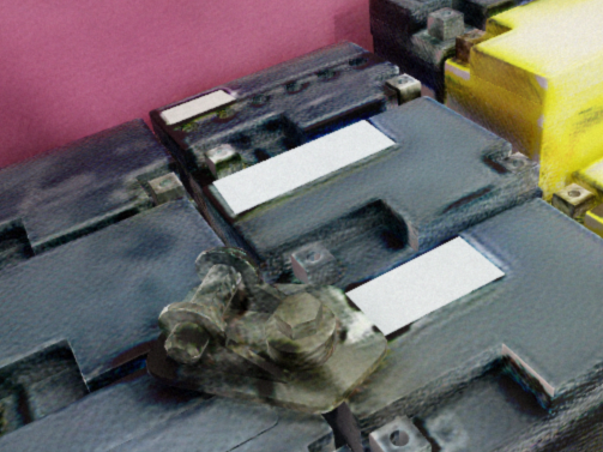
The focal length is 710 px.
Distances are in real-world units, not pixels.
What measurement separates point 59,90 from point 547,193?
0.709ft

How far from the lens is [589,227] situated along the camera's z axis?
261 mm

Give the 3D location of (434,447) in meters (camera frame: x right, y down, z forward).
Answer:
(0.035, 0.058, 0.184)

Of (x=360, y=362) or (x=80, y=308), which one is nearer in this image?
(x=360, y=362)

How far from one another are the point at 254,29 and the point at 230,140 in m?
0.09

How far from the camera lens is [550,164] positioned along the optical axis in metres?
0.28

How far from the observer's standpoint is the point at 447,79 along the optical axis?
29.7 cm

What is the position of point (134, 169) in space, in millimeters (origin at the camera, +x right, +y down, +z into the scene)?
(-66, -22, 279)

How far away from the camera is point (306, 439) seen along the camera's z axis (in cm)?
17.2

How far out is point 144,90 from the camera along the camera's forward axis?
337 mm

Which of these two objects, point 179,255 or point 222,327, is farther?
point 179,255

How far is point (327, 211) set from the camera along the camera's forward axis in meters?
0.24

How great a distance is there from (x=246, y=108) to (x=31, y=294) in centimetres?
12.2

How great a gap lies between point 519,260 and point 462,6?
0.14m

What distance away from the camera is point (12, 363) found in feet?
0.67

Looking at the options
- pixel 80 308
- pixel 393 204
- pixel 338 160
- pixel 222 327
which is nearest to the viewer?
pixel 222 327

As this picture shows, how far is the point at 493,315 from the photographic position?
20.4 cm
